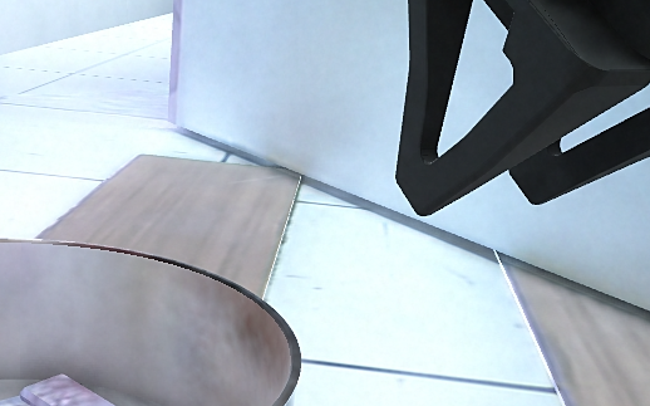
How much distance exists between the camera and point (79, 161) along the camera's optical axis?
2.565 feet

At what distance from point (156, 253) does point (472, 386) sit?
226mm

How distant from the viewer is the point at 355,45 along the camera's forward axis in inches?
28.06

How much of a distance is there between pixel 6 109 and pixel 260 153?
338 millimetres

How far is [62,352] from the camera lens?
0.335 m

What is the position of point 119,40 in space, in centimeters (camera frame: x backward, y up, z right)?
(-180.8, 32.7, -41.6)

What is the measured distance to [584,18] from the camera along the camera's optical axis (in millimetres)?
179

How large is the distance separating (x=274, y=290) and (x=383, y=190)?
20.3cm

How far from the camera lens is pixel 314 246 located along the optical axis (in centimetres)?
61.2

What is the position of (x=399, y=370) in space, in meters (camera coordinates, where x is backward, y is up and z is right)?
(-0.435, -0.081, 0.036)

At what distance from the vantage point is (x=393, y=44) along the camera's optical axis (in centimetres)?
68.0

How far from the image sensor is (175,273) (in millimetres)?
317

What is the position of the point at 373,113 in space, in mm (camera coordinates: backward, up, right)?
(-703, 68, 36)

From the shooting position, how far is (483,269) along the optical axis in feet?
1.979

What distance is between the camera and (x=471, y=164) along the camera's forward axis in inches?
8.34
